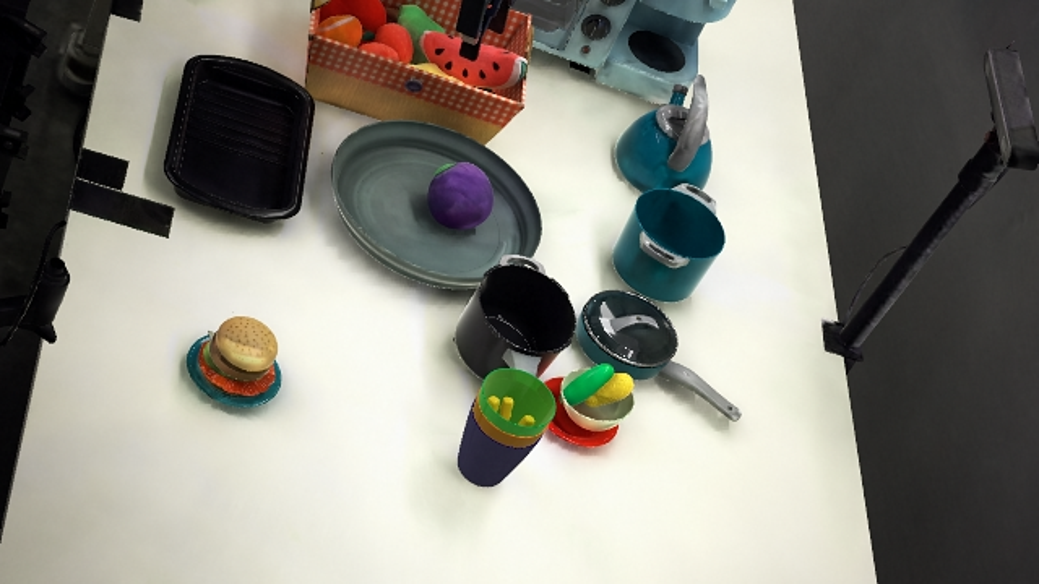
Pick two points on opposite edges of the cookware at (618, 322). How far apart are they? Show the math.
Physical span ≈ 11.3 cm
Edge pixels: (586, 306), (676, 351)
Apparent span = √((676 - 586)² + (351 - 306)²) = 101 px
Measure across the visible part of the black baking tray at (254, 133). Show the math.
Physical span ≈ 15.6 cm
Edge pixels: (172, 124), (308, 152)
Apparent span = √((308 - 172)² + (152 - 124)²) = 139 px
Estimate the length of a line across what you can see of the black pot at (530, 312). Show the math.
Physical span ≈ 13.5 cm
Edge pixels: (468, 368), (556, 280)
Apparent span = √((556 - 468)² + (368 - 280)²) = 124 px
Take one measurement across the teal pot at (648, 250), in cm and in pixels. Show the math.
Physical span ≈ 10.9 cm
Edge pixels: (630, 215), (709, 267)
Apparent span = √((709 - 630)² + (267 - 215)²) = 95 px
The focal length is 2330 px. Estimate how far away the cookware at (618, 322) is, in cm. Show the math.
Depth = focal length · physical span / apparent span = 2330 · 11.3 / 101 = 260.7 cm
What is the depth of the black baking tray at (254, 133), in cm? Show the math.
Depth = focal length · physical span / apparent span = 2330 · 15.6 / 139 = 261.5 cm
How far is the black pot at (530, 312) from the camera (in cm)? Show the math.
Depth = focal length · physical span / apparent span = 2330 · 13.5 / 124 = 253.7 cm
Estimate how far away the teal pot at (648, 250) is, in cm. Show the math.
Depth = focal length · physical span / apparent span = 2330 · 10.9 / 95 = 267.3 cm
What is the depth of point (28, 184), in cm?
357.7
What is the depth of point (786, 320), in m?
2.756
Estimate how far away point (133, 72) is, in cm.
262.9
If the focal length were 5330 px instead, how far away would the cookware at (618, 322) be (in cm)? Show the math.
Depth = focal length · physical span / apparent span = 5330 · 11.3 / 101 = 596.3 cm
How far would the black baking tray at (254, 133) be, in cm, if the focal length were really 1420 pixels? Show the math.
Depth = focal length · physical span / apparent span = 1420 · 15.6 / 139 = 159.4 cm
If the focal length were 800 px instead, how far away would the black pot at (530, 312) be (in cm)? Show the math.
Depth = focal length · physical span / apparent span = 800 · 13.5 / 124 = 87.1 cm
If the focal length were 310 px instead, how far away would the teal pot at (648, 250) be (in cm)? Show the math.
Depth = focal length · physical span / apparent span = 310 · 10.9 / 95 = 35.6 cm
